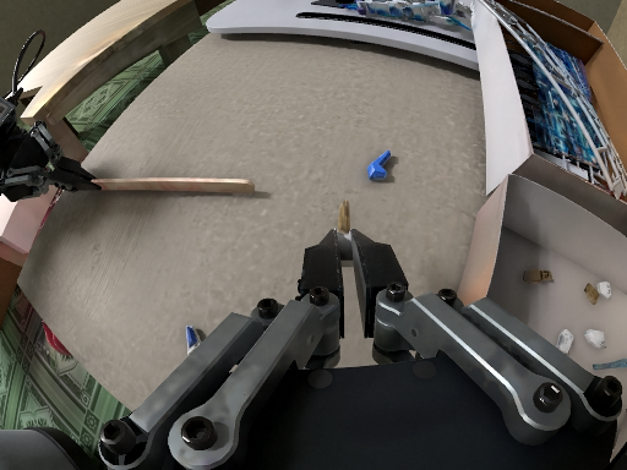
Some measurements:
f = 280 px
estimated depth of the flat stick at (238, 189): 20.8 centimetres.
estimated depth of the white model kit runner at (501, 18): 13.7 centimetres.
estimated depth of the spot at (334, 115): 24.6 centimetres.
estimated depth of the spot at (392, 191): 20.6 centimetres.
estimated depth of the spot at (281, 313): 5.6 centimetres.
estimated depth of the spot at (374, 278): 8.1 centimetres.
